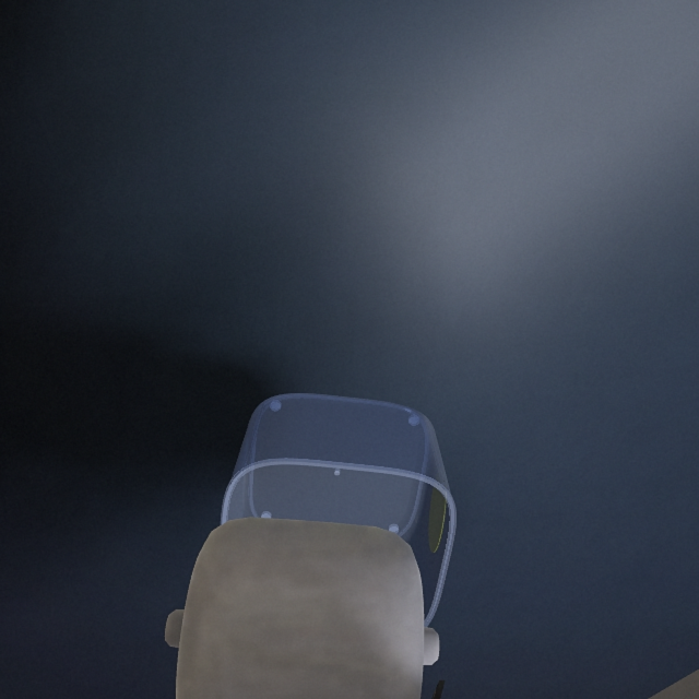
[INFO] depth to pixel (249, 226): 15 centimeters.
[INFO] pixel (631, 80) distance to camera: 13 centimeters.
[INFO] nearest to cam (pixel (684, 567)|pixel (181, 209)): Pixel (181, 209).
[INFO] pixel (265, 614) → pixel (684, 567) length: 14 centimeters.
